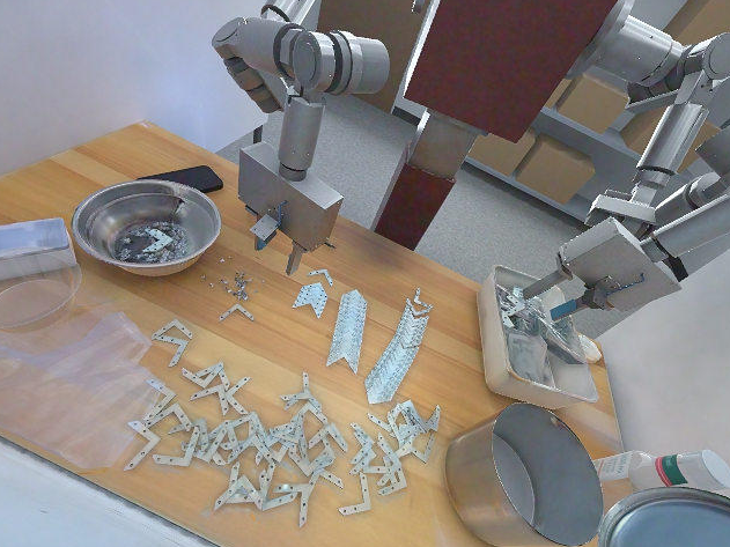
Check if the small open box at column 17, row 231 is closer to camera than the clear plastic bag at column 89, row 427. Reply YES or NO.
NO.

Determine whether point column 277, row 50 is positioned farther from the camera than the steel cylinder can at column 535, row 456. Reply YES or NO.
NO.

Identify the one closer to the camera: point column 622, row 246 or point column 574, row 374.
Point column 622, row 246.

What distance separates point column 273, row 183 from the camera?
About 424 millimetres.

